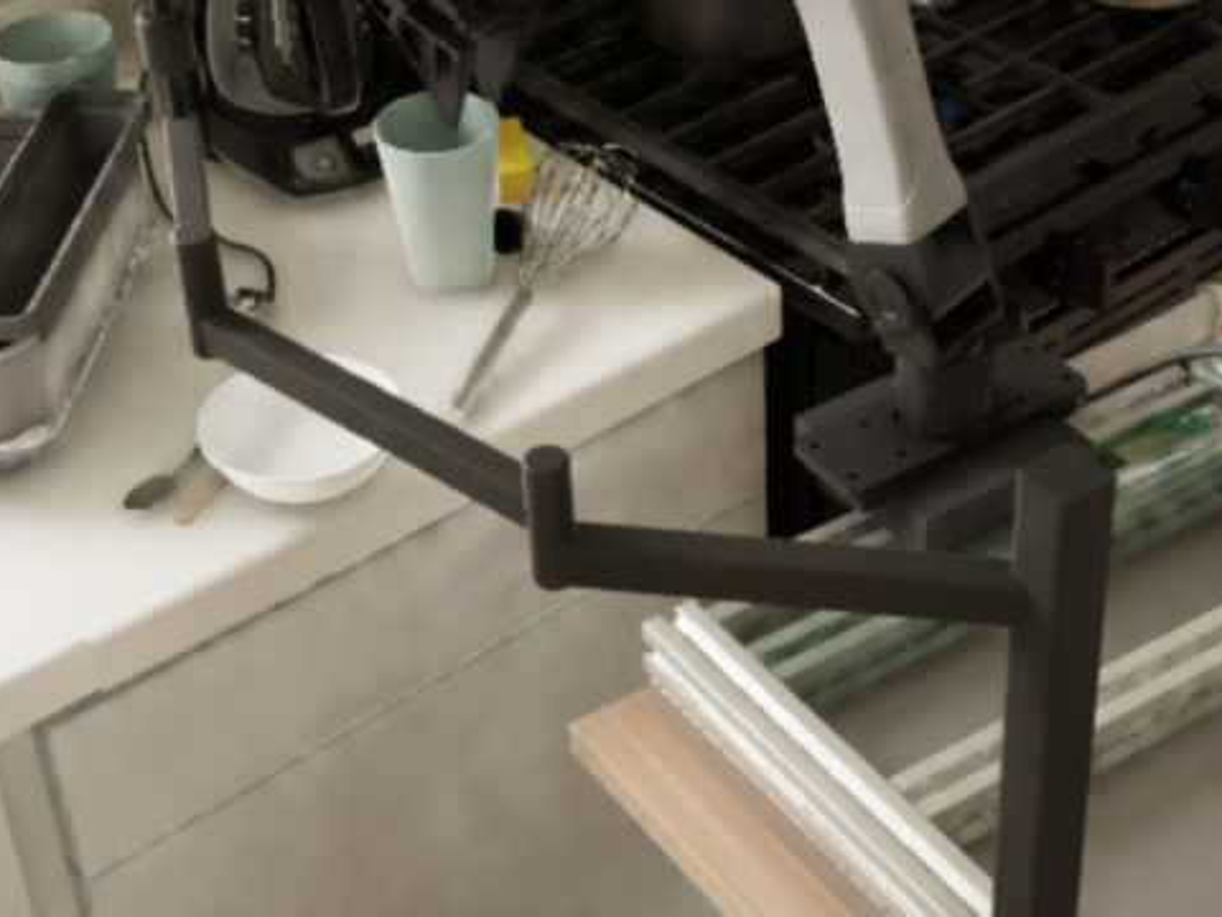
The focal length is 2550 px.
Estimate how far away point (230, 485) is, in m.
1.68
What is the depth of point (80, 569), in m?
1.61
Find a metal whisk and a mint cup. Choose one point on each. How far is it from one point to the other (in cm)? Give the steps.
Metal whisk: at (479, 375), depth ≈ 173.2 cm
Mint cup: at (446, 194), depth ≈ 177.5 cm
Offset in the image plane ≈ 13.0 cm
Depth offset = 177.5 - 173.2 = 4.3 cm
Total distance = √(offset in the image plane² + depth offset²) = √(13.0² + 4.3²) = 13.7 cm
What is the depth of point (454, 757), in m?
1.84
